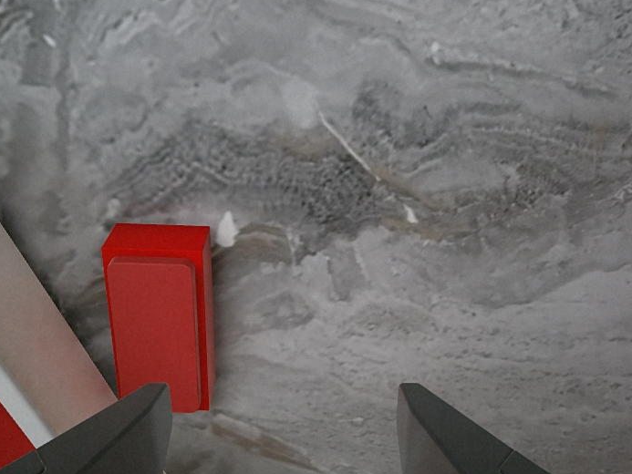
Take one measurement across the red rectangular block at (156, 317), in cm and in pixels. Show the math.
Real span ≈ 3.6 cm
Opposite edges: (109, 319), (213, 316)
Apparent span = sqrt((213 - 109)^2 + (319 - 316)^2) = 104 px
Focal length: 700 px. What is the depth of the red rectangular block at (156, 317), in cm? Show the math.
Depth = focal length * real span / apparent span = 700 * 3.6 / 104 = 24.2 cm
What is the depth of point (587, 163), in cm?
22.6
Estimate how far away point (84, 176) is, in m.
0.228
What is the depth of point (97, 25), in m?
0.206
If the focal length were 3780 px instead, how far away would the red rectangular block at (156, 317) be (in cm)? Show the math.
Depth = focal length * real span / apparent span = 3780 * 3.6 / 104 = 130.8 cm
